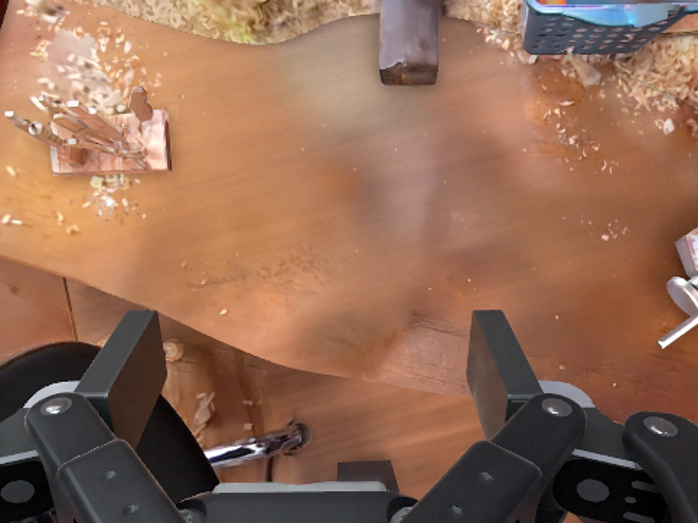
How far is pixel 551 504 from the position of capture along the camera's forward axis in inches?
4.70

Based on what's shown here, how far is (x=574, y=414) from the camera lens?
4.52 inches

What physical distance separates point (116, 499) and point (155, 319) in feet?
0.232

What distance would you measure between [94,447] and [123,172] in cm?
48.9

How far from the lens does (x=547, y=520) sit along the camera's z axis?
119mm

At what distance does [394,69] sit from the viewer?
538 mm

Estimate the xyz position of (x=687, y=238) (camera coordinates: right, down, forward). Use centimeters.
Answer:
(29.5, -2.0, 51.0)

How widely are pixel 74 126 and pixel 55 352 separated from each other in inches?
18.60

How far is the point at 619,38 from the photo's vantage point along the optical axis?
0.512 meters

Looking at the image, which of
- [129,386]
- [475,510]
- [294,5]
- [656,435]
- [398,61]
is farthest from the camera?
[294,5]

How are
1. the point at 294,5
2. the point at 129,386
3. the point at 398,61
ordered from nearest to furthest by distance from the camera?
1. the point at 129,386
2. the point at 398,61
3. the point at 294,5

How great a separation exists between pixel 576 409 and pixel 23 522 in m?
0.828

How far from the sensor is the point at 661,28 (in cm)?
48.4

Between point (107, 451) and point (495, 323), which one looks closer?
point (107, 451)

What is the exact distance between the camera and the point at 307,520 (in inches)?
3.71

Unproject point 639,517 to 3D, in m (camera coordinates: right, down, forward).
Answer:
(0.056, 0.050, 0.113)

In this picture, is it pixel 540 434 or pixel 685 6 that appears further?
pixel 685 6

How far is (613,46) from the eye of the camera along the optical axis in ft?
1.757

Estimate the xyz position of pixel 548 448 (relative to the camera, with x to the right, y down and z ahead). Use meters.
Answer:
(0.036, 0.034, 0.106)

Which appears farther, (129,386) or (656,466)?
(129,386)

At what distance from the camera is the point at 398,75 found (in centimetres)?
54.7

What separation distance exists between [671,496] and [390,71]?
0.493m
